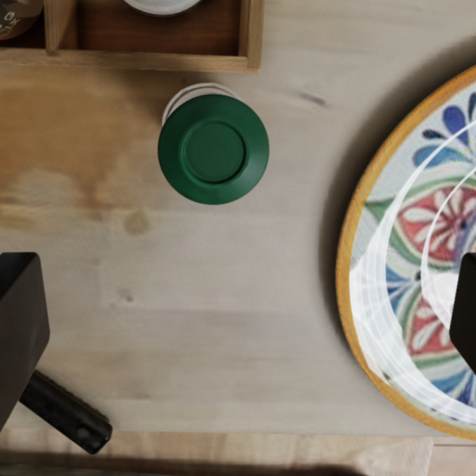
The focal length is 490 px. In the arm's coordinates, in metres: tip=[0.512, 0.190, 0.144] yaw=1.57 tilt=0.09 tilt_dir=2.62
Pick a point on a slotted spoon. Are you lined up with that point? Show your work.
Slotted spoon: pixel (37, 398)
Spot straight below the gripper: (228, 194)
Gap right in the image ≈ -0.115 m
Gap up in the image ≈ -0.160 m
Image right, in the arm's axes = (cos(yaw), sin(yaw)) = (cos(1.57), sin(1.57)) = (0.001, 1.000)
Image up, in the arm's axes = (-sin(yaw), cos(yaw)) = (-1.000, 0.001)
Move = gap right × image right + gap up × image up = -0.115 × (0.001, 1.000) + (-0.160) × (-1.000, 0.001) = (0.160, -0.115) m
Goal = tip + move = (0.512, 0.190) + (0.160, -0.115) = (0.672, 0.075) m
Distance to move = √(0.160² + (-0.115)²) = 0.197 m
Lined up (within 0.02 m)? 0.197 ≥ 0.02, so no
